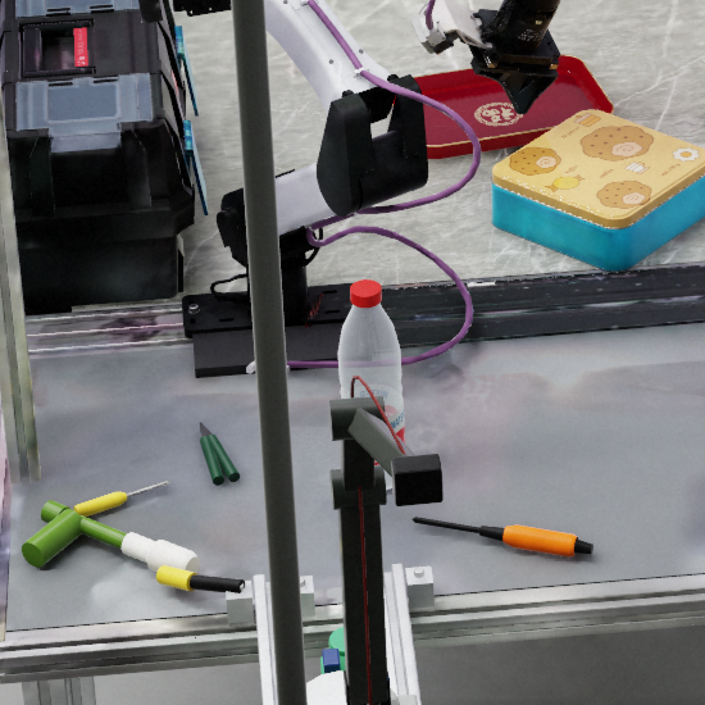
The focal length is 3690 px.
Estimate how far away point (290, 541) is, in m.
2.77
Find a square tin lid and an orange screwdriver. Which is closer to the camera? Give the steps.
Square tin lid: pixel (601, 165), depth: about 399.7 cm
Orange screwdriver: pixel (524, 542), depth: about 350.3 cm
Depths: 350.3 < 399.7
Closer: orange screwdriver
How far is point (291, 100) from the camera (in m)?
4.28
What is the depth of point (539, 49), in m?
4.04
